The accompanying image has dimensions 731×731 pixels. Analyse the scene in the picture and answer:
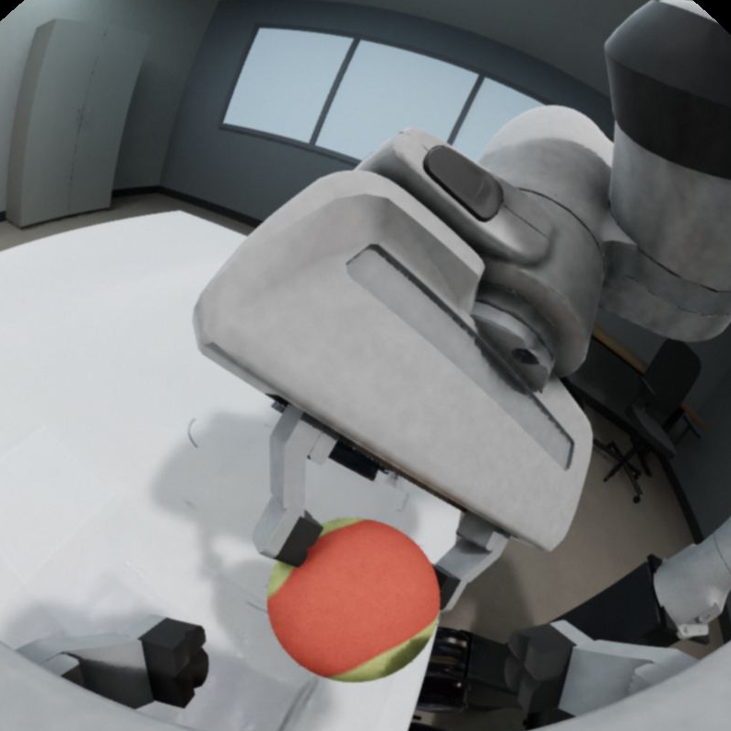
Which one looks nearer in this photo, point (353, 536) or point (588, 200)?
point (353, 536)

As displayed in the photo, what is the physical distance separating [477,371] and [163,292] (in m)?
0.479

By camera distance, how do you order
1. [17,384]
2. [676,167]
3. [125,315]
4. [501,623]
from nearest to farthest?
[676,167], [17,384], [125,315], [501,623]

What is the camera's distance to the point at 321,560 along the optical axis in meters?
0.102

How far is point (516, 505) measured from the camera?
134mm

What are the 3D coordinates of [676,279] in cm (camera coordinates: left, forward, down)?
(-14.0, 11.8, -4.3)

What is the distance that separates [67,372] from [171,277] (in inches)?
10.52

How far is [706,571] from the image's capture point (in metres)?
0.332

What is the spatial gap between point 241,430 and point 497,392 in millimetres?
251

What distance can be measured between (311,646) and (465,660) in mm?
478

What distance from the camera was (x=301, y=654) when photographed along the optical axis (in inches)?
3.47

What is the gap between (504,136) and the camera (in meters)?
0.162

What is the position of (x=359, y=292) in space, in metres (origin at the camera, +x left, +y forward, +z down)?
(0.002, 0.105, -0.021)

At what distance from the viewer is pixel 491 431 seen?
128 millimetres

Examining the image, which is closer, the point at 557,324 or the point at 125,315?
the point at 557,324

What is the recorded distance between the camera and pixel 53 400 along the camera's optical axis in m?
0.243

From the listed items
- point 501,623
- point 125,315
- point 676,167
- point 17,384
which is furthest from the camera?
point 501,623

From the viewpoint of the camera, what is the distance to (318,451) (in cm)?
10.4

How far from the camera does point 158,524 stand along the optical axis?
0.684 feet

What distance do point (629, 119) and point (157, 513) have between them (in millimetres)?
347

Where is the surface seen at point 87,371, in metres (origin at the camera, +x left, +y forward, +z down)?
(0.280, 0.288, -0.002)

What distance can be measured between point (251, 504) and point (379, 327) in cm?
21.2

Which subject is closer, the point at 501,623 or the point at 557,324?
the point at 557,324
